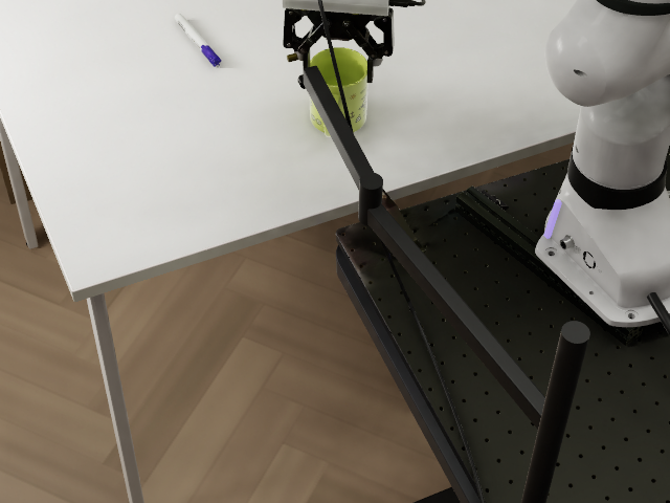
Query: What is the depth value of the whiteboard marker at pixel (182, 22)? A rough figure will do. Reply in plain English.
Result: It's about 7 ft away.
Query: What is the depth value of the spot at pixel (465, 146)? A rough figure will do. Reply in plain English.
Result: It's about 6 ft away.
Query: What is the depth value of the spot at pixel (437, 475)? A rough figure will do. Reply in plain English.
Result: It's about 8 ft away.
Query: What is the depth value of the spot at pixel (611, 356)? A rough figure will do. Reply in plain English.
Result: It's about 5 ft away.
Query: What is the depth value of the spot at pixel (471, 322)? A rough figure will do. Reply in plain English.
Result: It's about 4 ft away.
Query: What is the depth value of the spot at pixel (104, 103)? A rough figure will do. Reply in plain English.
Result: It's about 6 ft away.
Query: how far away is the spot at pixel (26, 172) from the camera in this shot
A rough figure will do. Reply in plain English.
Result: Roughly 6 ft from the viewpoint.
